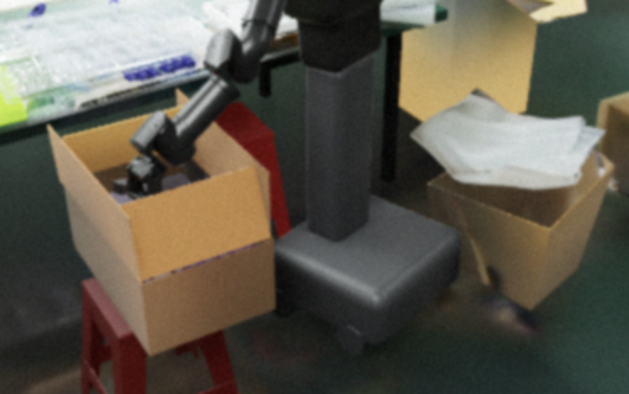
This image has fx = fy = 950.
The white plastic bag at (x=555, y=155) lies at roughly 10.4 feet from the camera.
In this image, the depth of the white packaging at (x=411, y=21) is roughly 10.0 feet.
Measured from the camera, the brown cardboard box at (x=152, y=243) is 7.1 feet away.
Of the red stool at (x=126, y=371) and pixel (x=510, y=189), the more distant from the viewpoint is pixel (x=510, y=189).
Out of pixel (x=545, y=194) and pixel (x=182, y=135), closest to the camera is pixel (x=182, y=135).
